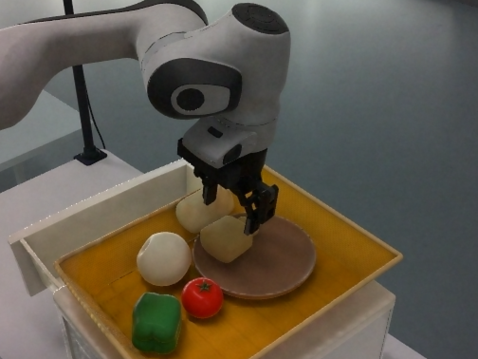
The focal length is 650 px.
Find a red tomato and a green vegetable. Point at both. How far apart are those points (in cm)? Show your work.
Red tomato: at (202, 303), depth ≈ 93.2 cm
Green vegetable: at (156, 331), depth ≈ 87.4 cm
Difference across the image ≈ 6.4 cm
Depth difference = 93.2 - 87.4 = 5.8 cm
Straight-line distance = √(difference across the image² + depth difference²) = √(6.4² + 5.8²) = 8.6 cm
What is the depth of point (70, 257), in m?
0.982
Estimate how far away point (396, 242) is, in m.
2.738
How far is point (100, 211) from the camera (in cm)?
124.7
